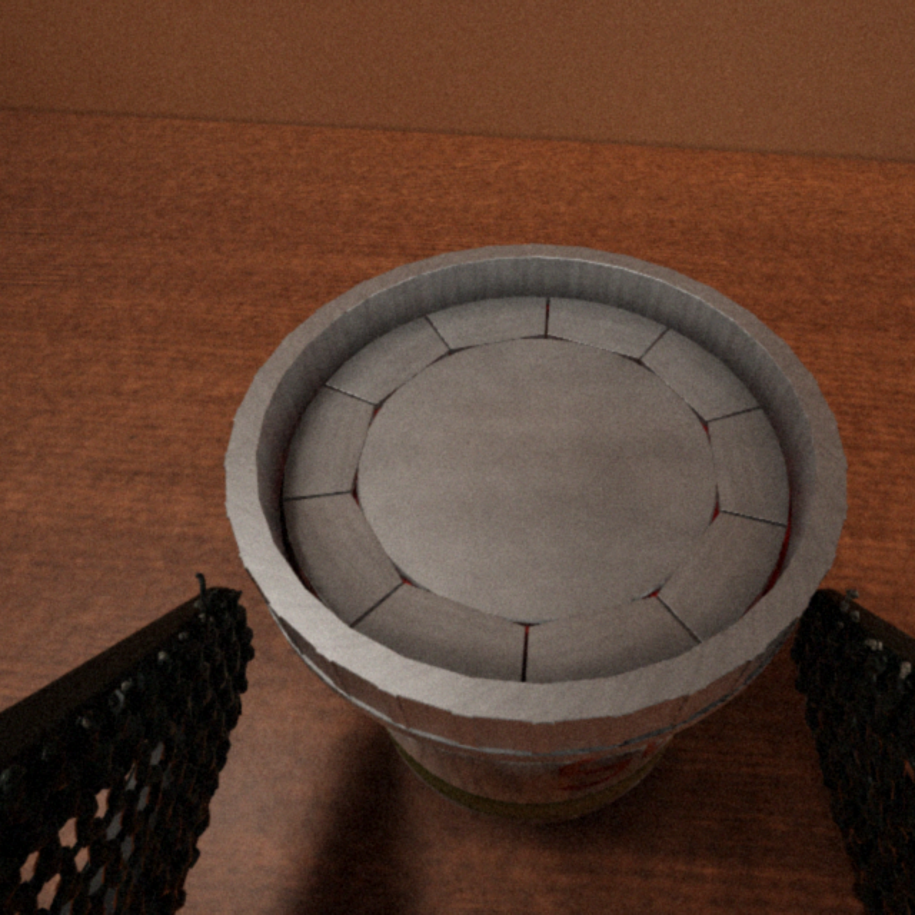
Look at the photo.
What's the lateral misalignment of point (472,153) relative to the jaws? -> left 21 mm
By how much should the gripper move forward to bring its tips level with point (472,153)? -> approximately 222 mm
how far is the hand from point (566,135) at the finger tips -> approximately 237 mm
